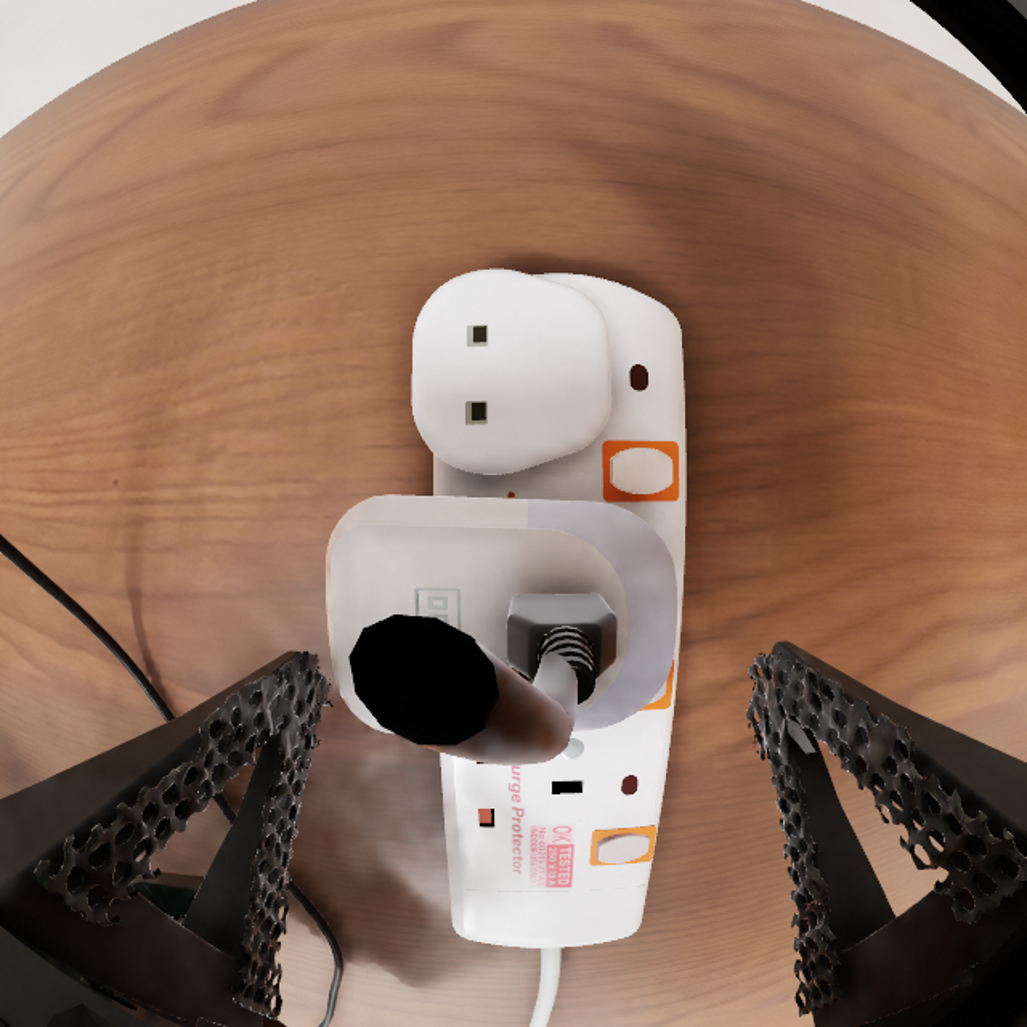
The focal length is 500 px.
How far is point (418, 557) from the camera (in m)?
0.087
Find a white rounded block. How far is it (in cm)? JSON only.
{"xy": [506, 358], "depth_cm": 11.5}
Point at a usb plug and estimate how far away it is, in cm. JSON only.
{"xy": [528, 615], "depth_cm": 6.8}
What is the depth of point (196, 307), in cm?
14.6
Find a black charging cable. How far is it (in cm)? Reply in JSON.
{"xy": [424, 697], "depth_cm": 2.0}
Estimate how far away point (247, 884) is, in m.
0.064
